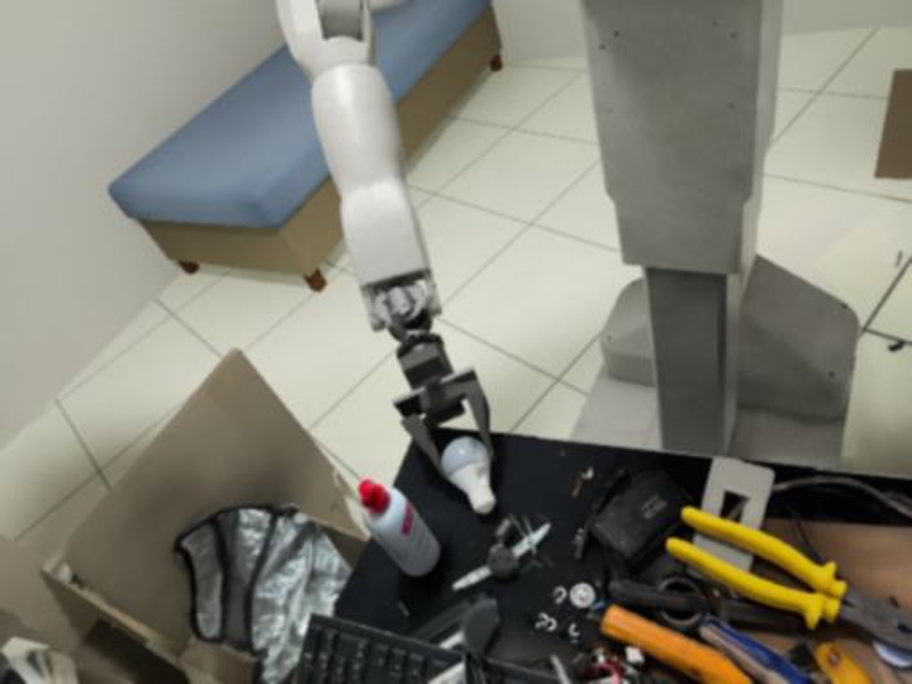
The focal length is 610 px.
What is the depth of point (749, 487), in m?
0.603
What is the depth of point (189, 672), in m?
1.021
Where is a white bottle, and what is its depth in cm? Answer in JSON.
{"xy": [385, 528], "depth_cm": 57.5}
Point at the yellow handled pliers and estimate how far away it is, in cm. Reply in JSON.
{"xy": [829, 608], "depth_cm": 49.5}
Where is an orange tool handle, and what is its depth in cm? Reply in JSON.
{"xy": [633, 631], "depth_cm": 52.7}
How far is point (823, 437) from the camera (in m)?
1.171
